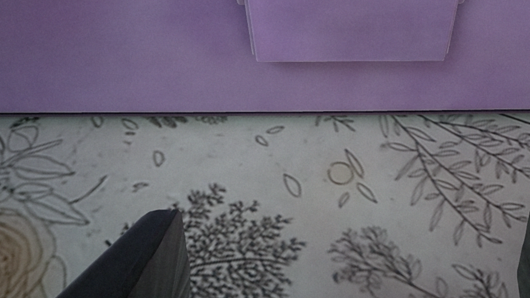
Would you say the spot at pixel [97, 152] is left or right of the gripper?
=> left
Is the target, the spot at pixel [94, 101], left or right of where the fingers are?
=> left
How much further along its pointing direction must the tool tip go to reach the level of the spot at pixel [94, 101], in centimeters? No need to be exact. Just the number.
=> 10
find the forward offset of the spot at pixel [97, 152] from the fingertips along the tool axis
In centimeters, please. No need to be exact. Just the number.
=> 9
